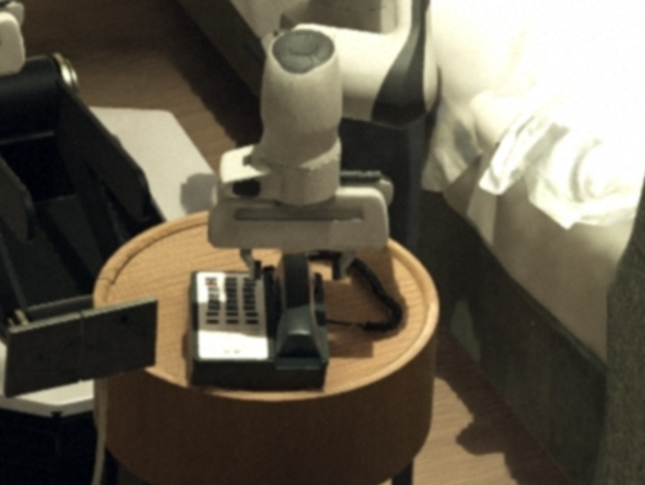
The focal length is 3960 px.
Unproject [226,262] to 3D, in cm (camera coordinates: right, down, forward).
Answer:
(-11.2, 2.3, 463.2)

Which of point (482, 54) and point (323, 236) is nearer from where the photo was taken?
point (323, 236)

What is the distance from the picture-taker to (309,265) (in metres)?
4.530

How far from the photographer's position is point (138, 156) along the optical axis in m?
5.332

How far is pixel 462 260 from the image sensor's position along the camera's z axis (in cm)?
522.1

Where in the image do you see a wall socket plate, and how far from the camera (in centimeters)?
[71, 345], 414.9 centimeters

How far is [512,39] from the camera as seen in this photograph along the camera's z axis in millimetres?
5070

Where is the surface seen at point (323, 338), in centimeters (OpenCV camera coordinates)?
(0.1, 10.8, 442.8)

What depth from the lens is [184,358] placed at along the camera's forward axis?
4.465 meters

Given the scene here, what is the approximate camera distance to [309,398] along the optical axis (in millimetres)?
4401

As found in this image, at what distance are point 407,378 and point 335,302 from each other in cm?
14.9

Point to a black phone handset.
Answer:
[298,306]

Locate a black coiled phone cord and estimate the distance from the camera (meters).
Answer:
[373, 280], 4.584 meters

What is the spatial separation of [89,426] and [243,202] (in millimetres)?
639

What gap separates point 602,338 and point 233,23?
45.04 inches

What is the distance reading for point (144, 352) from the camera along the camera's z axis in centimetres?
418.4

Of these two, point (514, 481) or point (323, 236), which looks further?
point (514, 481)

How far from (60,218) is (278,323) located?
0.998m

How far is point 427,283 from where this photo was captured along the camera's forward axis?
4599mm
